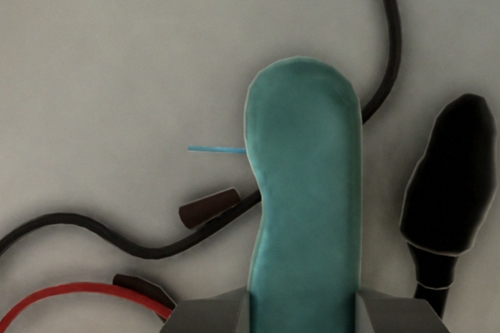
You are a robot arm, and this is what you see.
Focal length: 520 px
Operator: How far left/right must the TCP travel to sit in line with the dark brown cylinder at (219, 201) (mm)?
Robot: 22 mm to the left
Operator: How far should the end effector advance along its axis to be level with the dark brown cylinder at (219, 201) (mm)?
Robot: 5 mm
